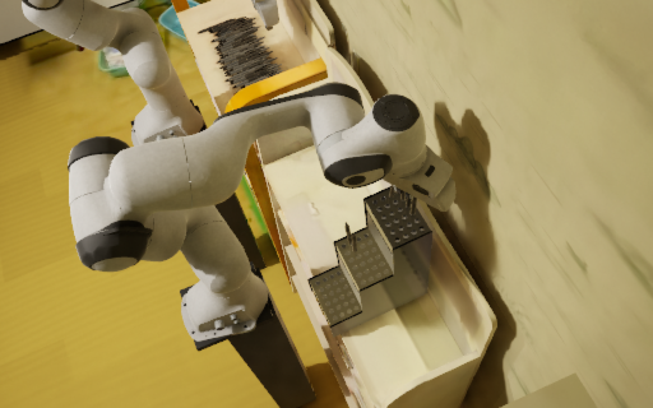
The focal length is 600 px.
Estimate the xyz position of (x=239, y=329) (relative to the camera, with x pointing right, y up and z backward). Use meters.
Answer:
(-0.218, -0.313, -1.486)

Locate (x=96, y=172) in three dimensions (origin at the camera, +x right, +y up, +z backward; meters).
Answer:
(-0.351, 0.048, -0.908)

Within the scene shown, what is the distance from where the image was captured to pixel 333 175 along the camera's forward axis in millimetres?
946

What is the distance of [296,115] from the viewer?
3.211ft

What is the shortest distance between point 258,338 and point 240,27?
1.059 m

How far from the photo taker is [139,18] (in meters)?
1.538

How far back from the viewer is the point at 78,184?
0.908m

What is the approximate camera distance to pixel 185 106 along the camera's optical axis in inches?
68.40

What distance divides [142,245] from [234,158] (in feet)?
0.641

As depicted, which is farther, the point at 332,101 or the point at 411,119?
the point at 332,101

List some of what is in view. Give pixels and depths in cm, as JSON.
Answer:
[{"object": "three-tier rack", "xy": [370, 291], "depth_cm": 134.5}]

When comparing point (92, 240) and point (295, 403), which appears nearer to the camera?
point (92, 240)

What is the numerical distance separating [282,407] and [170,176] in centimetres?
163.1

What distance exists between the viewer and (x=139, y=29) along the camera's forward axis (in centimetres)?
152.1

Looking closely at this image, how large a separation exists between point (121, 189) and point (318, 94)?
1.130ft

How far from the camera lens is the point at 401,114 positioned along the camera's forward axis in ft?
2.961

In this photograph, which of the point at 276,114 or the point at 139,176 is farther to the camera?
the point at 276,114

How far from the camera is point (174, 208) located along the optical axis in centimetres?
88.4
